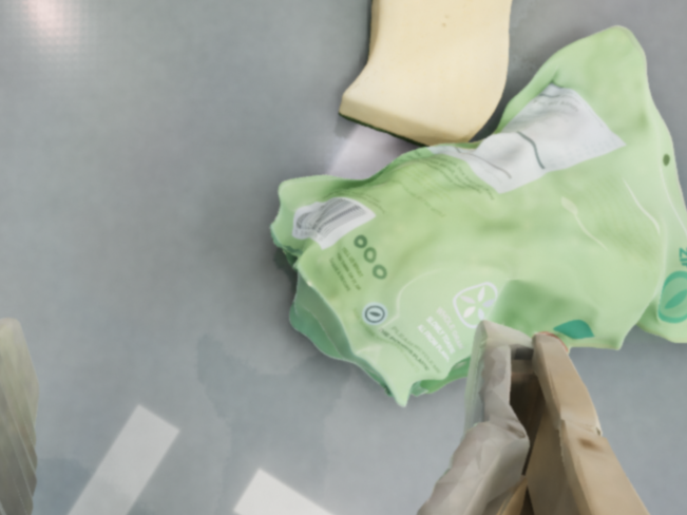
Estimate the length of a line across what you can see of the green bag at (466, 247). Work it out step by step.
Actual span ≈ 19.7 cm
Edges: (292, 303), (678, 180)
Span in the image = √((678 − 292)² + (303 − 180)²) = 405 px
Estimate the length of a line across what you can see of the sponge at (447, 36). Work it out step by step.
Actual span ≈ 7.2 cm
Edges: (371, 14), (508, 54)
Span in the image = √((508 − 371)² + (54 − 14)²) = 143 px
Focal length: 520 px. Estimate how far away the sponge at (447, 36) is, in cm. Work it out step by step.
Depth = focal length × actual span / span in the image = 520 × 7.2 / 143 = 26.2 cm
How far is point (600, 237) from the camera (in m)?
0.219
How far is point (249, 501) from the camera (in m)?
0.271
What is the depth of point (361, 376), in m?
0.275
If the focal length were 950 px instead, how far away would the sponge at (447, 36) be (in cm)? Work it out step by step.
Depth = focal length × actual span / span in the image = 950 × 7.2 / 143 = 47.8 cm
